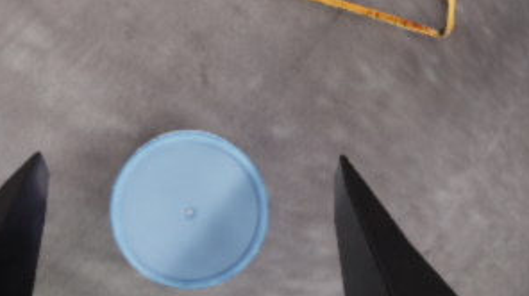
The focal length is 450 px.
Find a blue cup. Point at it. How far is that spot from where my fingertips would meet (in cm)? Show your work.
Where the fingertips would meet: pixel (187, 164), depth ≈ 13.2 cm
Blue cup: pixel (193, 195), depth ≈ 15.6 cm
Ahead = object depth - fingertip depth = 15.6 - 13.2 = 2.4 cm
Right of the fingertips ≈ 0.0 cm
Down from the fingertips ≈ 1.4 cm
Straight-line distance = sqrt(ahead^2 + right^2 + down^2) = sqrt(2.4^2 + 0.0^2 + 1.4^2) = 2.8 cm
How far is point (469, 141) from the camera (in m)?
0.28
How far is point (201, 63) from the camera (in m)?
0.27
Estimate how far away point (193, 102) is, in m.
0.27
